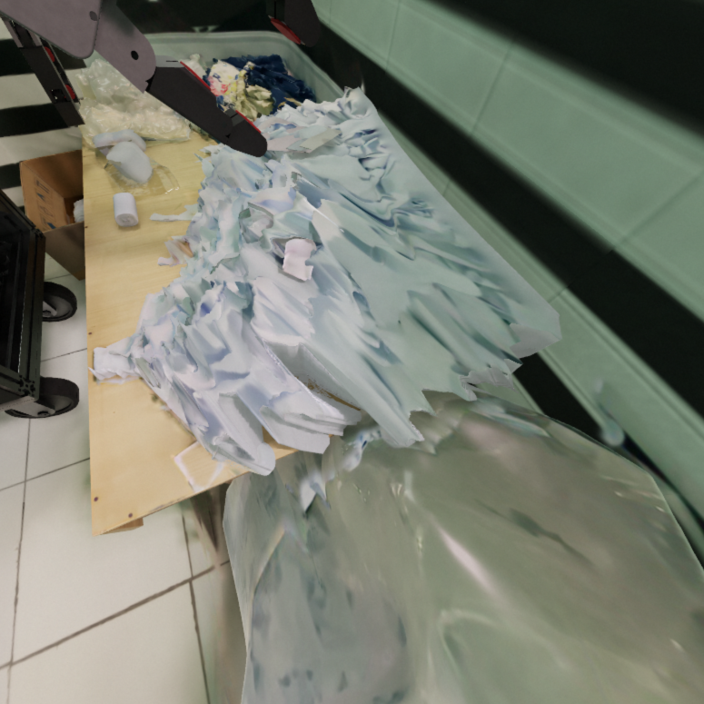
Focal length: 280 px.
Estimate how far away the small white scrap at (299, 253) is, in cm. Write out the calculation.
Actual span: about 5.6 cm
Endpoints: (295, 276), (303, 238)
Span in pixels = sqrt((303 - 295)^2 + (276 - 238)^2) = 39 px
Distance from the camera = focal length * actual span / span in pixels = 280 * 5.6 / 39 = 40.2 cm
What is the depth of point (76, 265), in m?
0.959
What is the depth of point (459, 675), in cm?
26.9
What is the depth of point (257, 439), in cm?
42.8
